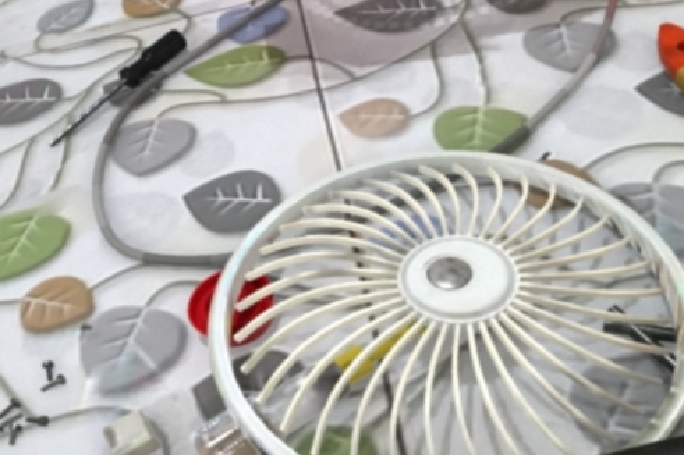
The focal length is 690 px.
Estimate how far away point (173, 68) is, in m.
0.43
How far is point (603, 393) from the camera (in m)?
0.24
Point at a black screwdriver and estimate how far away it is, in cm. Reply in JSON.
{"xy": [169, 50], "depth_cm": 43.9}
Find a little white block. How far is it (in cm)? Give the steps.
Position in the image: (121, 444)
Edge pixels: (110, 450), (151, 427)
Size in pixels = √((151 - 110)² + (450 - 427)²) = 47 px
Actual size ≈ 1.8 cm
Depth = focal length · actual size / size in pixels = 690 · 1.8 / 47 = 26.4 cm
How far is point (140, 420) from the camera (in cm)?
27.7
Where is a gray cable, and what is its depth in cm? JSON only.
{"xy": [155, 80], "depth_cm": 42.8}
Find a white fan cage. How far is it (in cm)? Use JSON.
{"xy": [450, 297], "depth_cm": 26.0}
